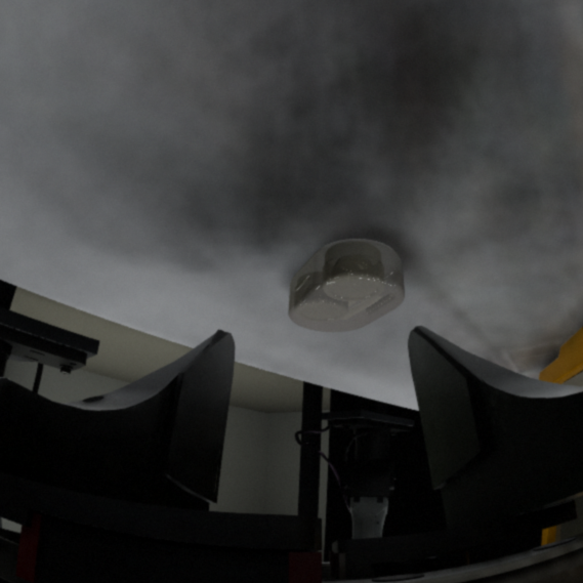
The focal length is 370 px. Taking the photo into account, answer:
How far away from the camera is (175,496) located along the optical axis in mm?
86

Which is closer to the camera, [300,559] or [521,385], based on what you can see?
[300,559]

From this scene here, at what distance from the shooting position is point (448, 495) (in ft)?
0.330

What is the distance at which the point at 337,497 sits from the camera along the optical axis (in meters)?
1.326

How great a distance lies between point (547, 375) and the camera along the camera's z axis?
0.273 meters

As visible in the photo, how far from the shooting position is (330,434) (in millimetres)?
1483

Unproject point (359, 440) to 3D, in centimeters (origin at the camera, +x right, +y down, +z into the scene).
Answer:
(12.1, 26.6, 61.1)

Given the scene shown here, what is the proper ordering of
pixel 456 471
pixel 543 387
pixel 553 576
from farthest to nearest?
pixel 456 471, pixel 543 387, pixel 553 576

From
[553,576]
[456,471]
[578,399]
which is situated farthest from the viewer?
[456,471]

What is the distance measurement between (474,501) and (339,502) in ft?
4.840

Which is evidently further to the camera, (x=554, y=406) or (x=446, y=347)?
(x=446, y=347)

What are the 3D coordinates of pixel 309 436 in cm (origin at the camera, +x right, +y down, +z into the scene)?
(7.1, 57.5, 137.1)

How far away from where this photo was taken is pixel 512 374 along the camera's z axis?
80 mm

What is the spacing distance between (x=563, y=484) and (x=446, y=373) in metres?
0.056

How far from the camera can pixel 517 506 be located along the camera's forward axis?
5.8cm

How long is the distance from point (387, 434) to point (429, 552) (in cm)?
60.6

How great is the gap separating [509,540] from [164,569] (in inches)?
52.42

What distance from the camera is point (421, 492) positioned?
1.129 m

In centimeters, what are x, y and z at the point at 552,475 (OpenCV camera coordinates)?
(4.6, 3.2, 4.7)

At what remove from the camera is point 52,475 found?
0.042 metres

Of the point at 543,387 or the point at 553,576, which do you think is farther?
the point at 543,387

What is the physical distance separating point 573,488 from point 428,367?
0.076m

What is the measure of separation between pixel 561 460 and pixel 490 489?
0.109ft
